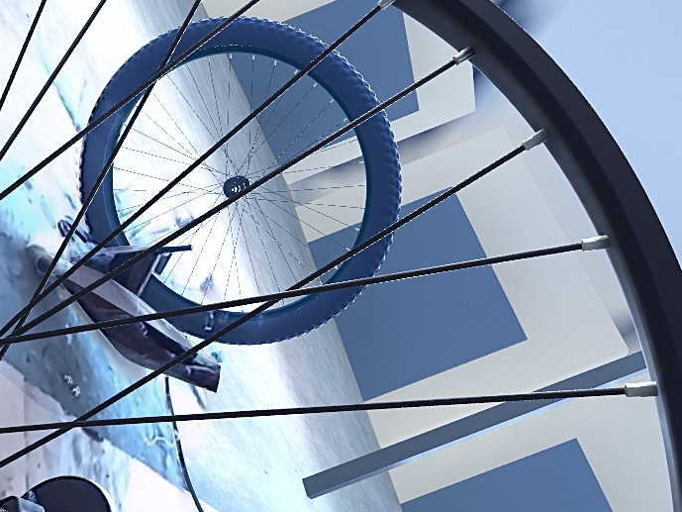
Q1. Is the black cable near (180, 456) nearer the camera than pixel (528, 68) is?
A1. Nope

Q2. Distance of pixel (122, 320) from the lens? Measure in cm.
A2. 24.7 centimeters

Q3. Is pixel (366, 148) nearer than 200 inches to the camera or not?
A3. Yep

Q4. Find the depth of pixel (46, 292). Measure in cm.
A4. 30.6 centimeters

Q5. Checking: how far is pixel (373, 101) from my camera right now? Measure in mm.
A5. 1735 millimeters

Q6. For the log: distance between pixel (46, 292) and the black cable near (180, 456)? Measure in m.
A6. 1.678 meters

